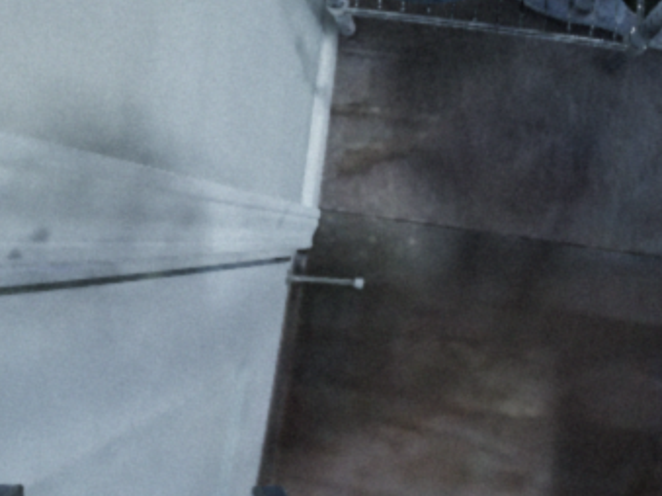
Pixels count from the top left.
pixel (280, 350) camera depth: 1103 mm
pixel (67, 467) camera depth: 461 mm
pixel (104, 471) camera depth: 514 mm
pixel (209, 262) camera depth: 679 mm
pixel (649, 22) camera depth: 807 mm
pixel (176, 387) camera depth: 629 mm
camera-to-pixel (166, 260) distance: 565 mm
